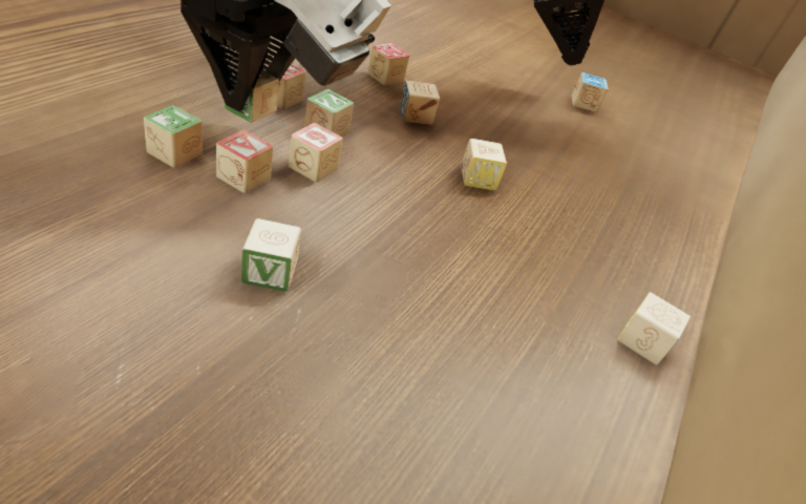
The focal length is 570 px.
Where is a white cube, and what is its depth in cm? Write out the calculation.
Position in the image: (647, 328)
Edge pixels: (638, 353), (671, 304)
Size in the image = sqrt((671 - 638)^2 + (353 - 304)^2) = 59 px
Physical size: about 4.0 cm
Distance from the camera = focal length * physical size / size in the image = 570 * 4.0 / 59 = 38.6 cm
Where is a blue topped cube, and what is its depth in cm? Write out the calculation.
Position in the image: (596, 86)
Edge pixels: (582, 109), (596, 76)
Size in the image = sqrt((596 - 582)^2 + (109 - 76)^2) = 36 px
Physical size: about 4.1 cm
Distance from the camera = focal length * physical size / size in the image = 570 * 4.1 / 36 = 64.9 cm
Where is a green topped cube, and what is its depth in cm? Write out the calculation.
Position in the image: (174, 144)
Edge pixels: (171, 106), (176, 166)
Size in the image = sqrt((176 - 171)^2 + (166 - 106)^2) = 60 px
Physical size: about 4.8 cm
Distance from the camera = focal length * physical size / size in the image = 570 * 4.8 / 60 = 45.6 cm
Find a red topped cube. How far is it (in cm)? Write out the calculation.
Position in the image: (310, 143)
Edge pixels: (290, 139), (337, 164)
Size in the image = sqrt((337 - 290)^2 + (164 - 139)^2) = 53 px
Physical size: about 4.4 cm
Distance from the camera = focal length * physical size / size in the image = 570 * 4.4 / 53 = 47.3 cm
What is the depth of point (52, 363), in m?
0.30
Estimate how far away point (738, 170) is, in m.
0.64
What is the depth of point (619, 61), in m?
0.82
